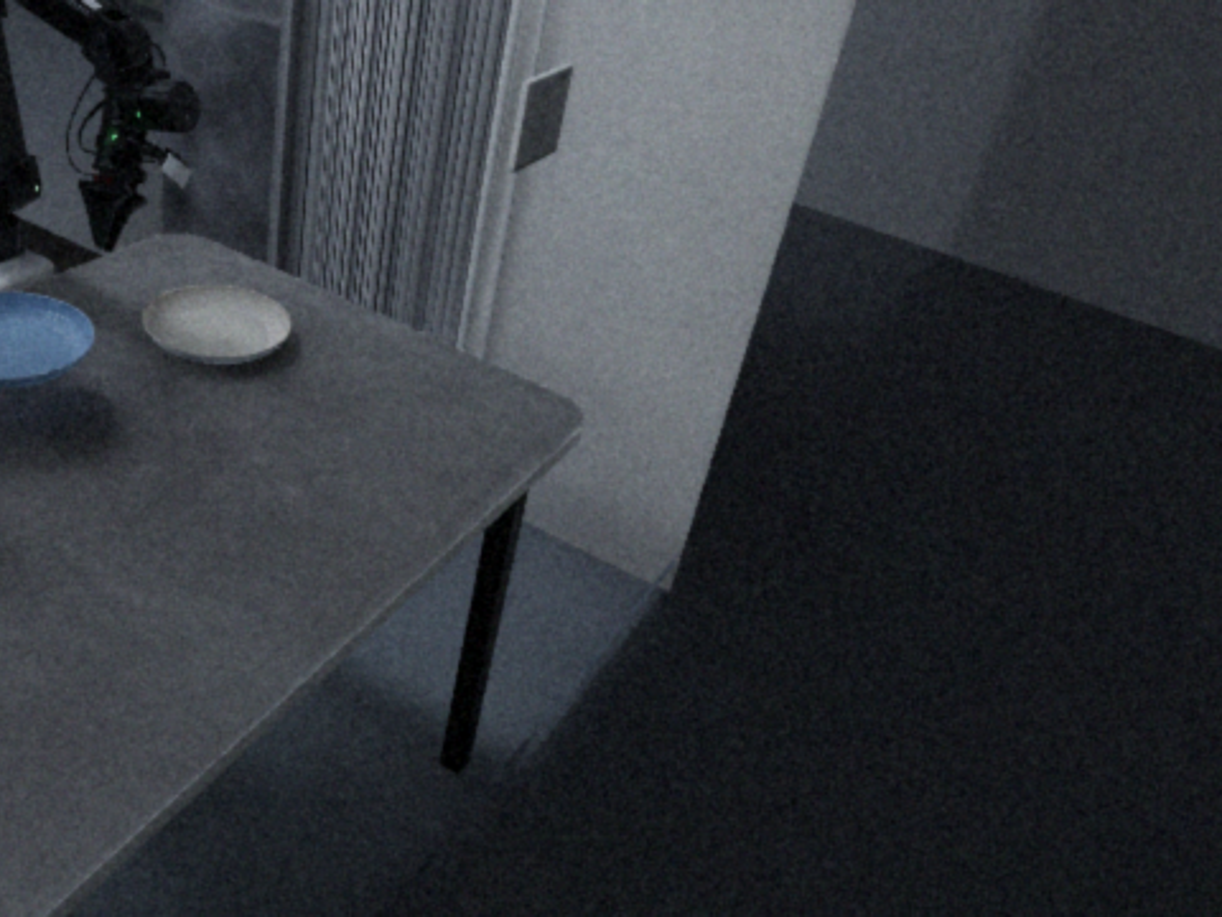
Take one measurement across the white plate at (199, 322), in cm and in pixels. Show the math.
Actual span ≈ 19.7 cm
Edges: (142, 324), (289, 324)
Apparent span = 289 - 142 = 147 px
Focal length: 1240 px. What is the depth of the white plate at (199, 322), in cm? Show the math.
Depth = focal length × actual span / apparent span = 1240 × 19.7 / 147 = 166.2 cm
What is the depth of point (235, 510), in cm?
138.1
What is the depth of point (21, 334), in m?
1.489
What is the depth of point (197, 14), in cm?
317.5
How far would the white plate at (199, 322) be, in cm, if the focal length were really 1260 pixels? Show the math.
Depth = focal length × actual span / apparent span = 1260 × 19.7 / 147 = 168.9 cm
